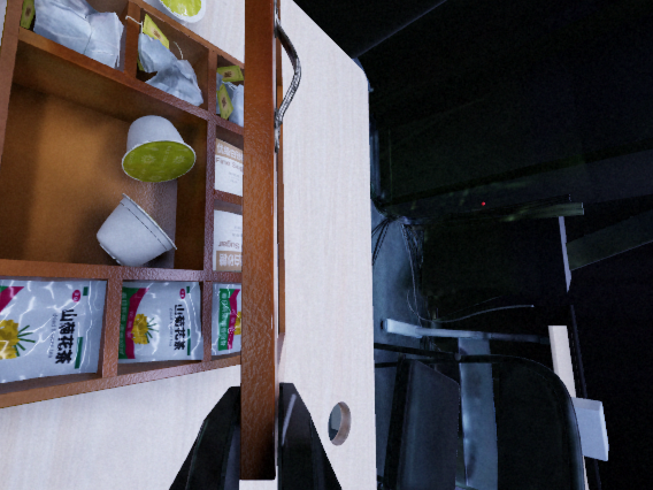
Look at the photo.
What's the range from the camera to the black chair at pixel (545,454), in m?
Around 0.727 m.
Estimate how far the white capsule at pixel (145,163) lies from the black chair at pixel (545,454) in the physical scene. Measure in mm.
About 898 mm apart.
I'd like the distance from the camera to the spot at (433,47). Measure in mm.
1535 mm from the camera.
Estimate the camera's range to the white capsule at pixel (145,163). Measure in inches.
Approximately 8.8 in.
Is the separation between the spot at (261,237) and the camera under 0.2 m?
Yes
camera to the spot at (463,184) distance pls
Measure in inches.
I'd estimate 62.1 in.
